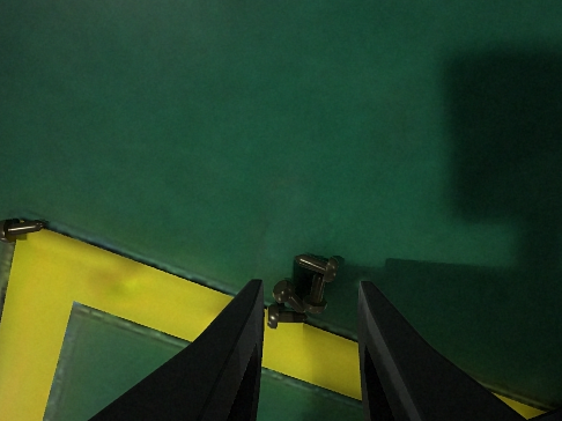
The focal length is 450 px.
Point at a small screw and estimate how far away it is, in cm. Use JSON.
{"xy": [318, 265], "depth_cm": 12.7}
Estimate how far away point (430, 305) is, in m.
0.136
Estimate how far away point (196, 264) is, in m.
0.134
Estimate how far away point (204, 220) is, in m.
0.128
